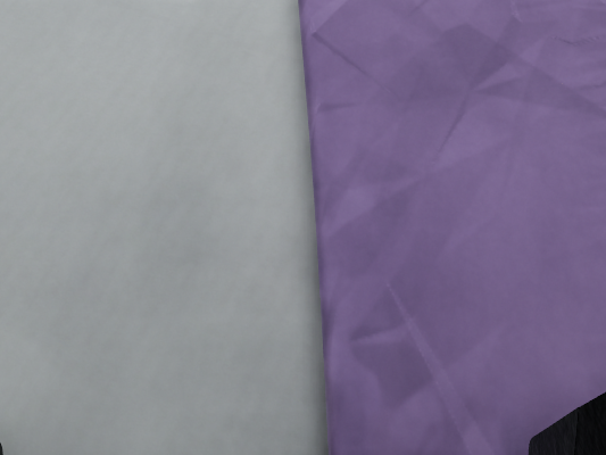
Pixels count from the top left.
Question: Compute the depth difference, the point at <221, 52> minus the point at <425, 251>.
Answer: 3.2 centimetres

Question: Can you measure the point at <425, 251> to the point at <547, 40>?
Answer: 8.0 centimetres

Question: What is the distance between the camera and the point at <547, 40>?
Answer: 17.7 centimetres

